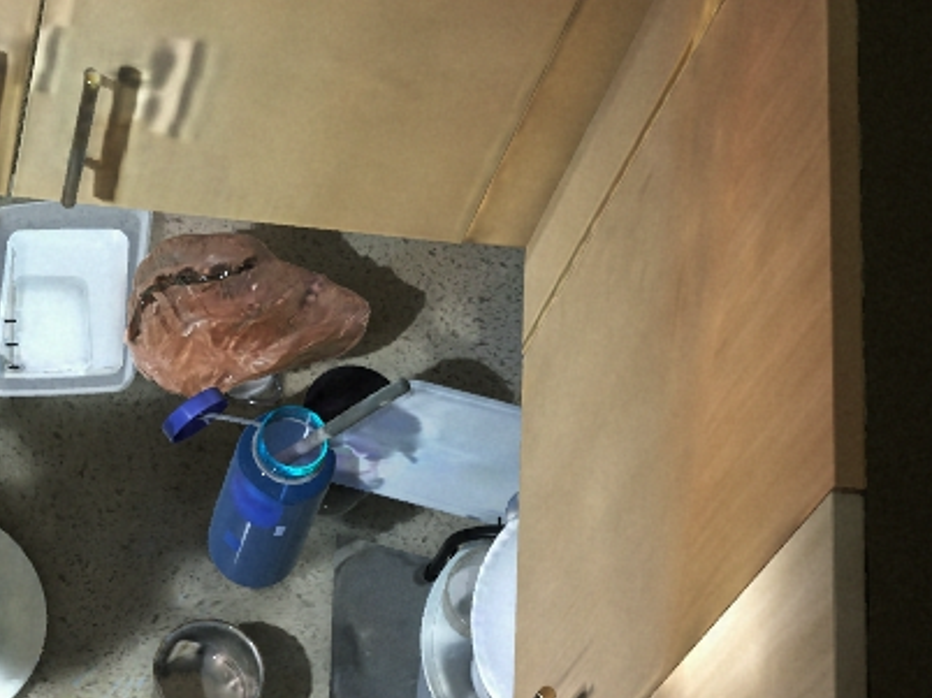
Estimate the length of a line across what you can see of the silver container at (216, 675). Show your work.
Physical size ~ 10.6 cm
Opposite edges: (153, 680), (266, 680)
Size in the image = 266 - 153 = 113 px
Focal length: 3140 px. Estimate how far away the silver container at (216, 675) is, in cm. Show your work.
Distance = focal length * physical size / size in the image = 3140 * 10.6 / 113 = 294.5 cm
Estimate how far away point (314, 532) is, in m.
3.052
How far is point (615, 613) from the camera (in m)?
2.084
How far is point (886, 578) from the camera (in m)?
1.614
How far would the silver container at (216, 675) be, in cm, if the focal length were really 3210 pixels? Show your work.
Distance = focal length * physical size / size in the image = 3210 * 10.6 / 113 = 301.1 cm
